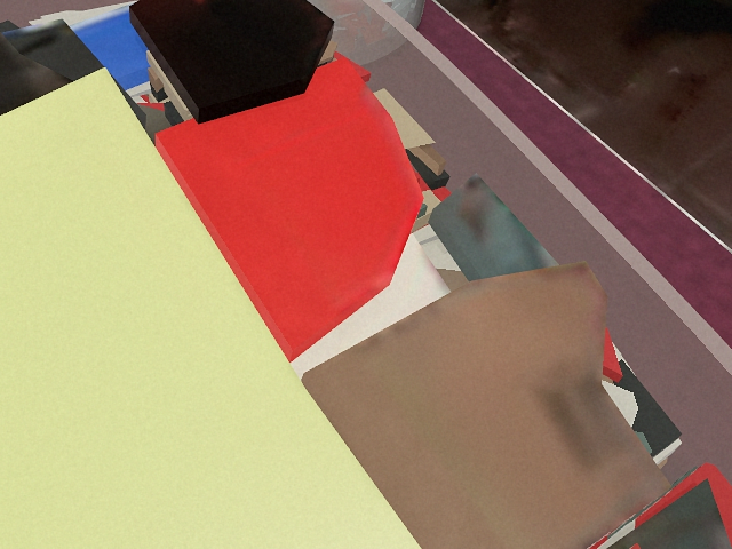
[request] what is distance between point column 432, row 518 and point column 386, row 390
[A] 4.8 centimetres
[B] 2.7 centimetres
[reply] [B]
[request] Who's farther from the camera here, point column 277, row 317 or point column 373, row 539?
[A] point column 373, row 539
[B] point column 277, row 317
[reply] [B]
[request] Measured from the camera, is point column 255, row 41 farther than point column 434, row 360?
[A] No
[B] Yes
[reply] [B]
